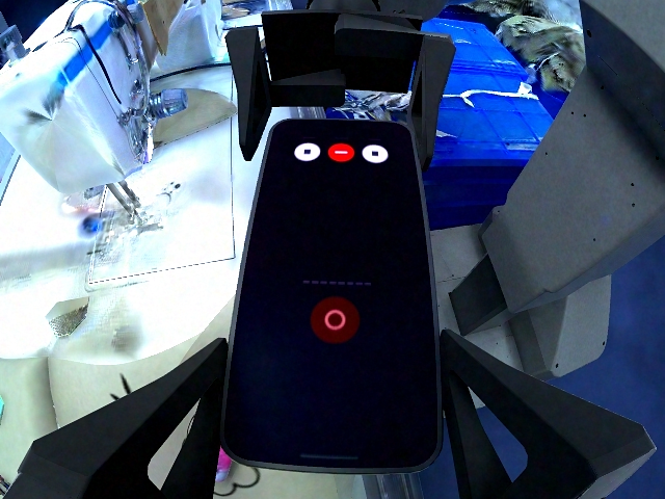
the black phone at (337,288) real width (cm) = 7
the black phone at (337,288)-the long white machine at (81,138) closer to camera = black phone
